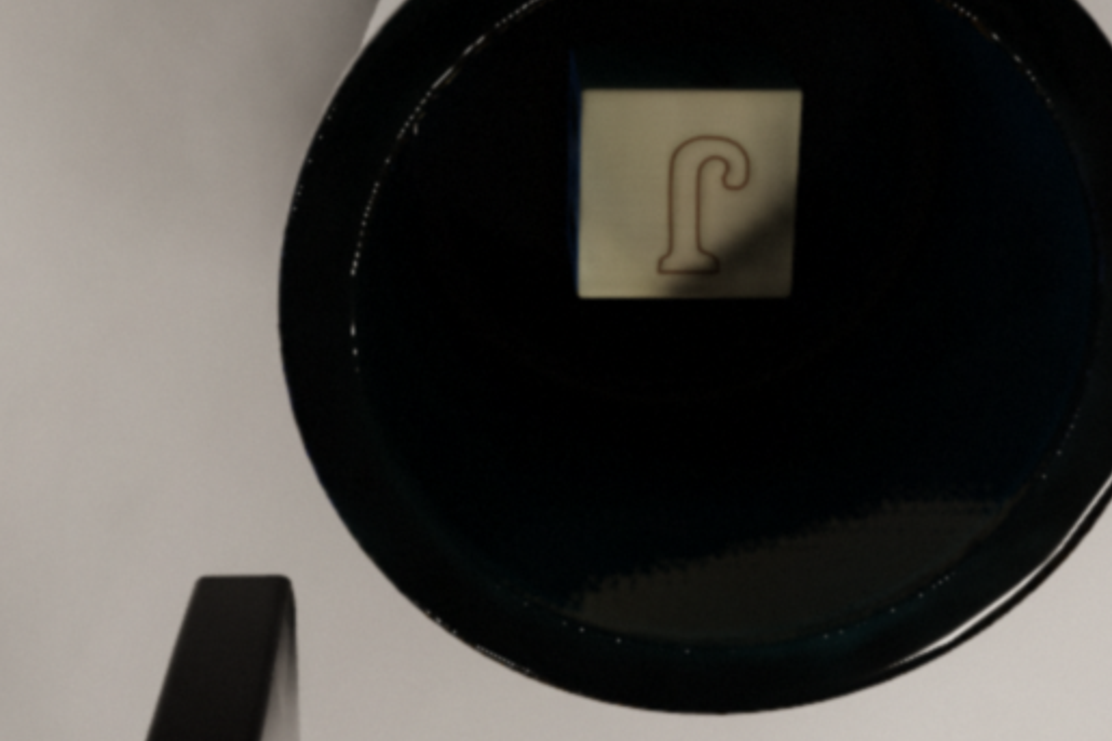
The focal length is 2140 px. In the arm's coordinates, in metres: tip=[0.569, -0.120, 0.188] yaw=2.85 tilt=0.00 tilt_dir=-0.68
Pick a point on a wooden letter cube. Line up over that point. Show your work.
Wooden letter cube: pixel (707, 130)
Spot straight below the gripper: (683, 191)
Error right in the picture ~ 0.004 m
Error up in the picture ~ 0.008 m
Picture right, in the arm's axes = (cos(yaw), sin(yaw)) = (cos(2.85), sin(2.85)) = (-0.958, 0.287)
Picture up, in the arm's axes = (-sin(yaw), cos(yaw)) = (-0.287, -0.958)
Move = error right * picture right + error up * picture up = 0.004 * (-0.958, 0.287) + 0.008 * (-0.287, -0.958) = (-0.006, -0.007) m
Target = tip + move = (0.569, -0.120) + (-0.006, -0.007) = (0.563, -0.127) m
Distance to move = sqrt((-0.006)**2 + (-0.007)**2) = 0.009 m
Lined up before the move (within 0.02 m)? 0.009 < 0.02, so yes
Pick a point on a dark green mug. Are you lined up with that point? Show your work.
Dark green mug: pixel (771, 452)
Spot straight below the gripper: (683, 191)
Error right in the picture ~ 0.015 m
Error up in the picture ~ -0.040 m
Picture right, in the arm's axes = (cos(yaw), sin(yaw)) = (cos(2.85), sin(2.85)) = (-0.958, 0.287)
Picture up, in the arm's axes = (-sin(yaw), cos(yaw)) = (-0.287, -0.958)
Move = error right * picture right + error up * picture up = 0.015 * (-0.958, 0.287) + (-0.040) * (-0.287, -0.958) = (-0.003, 0.043) m
Target = tip + move = (0.569, -0.120) + (-0.003, 0.043) = (0.566, -0.077) m
Distance to move = sqrt((-0.003)**2 + 0.043**2) = 0.043 m
Lined up (within 0.02 m)? 0.043 >= 0.02, so no
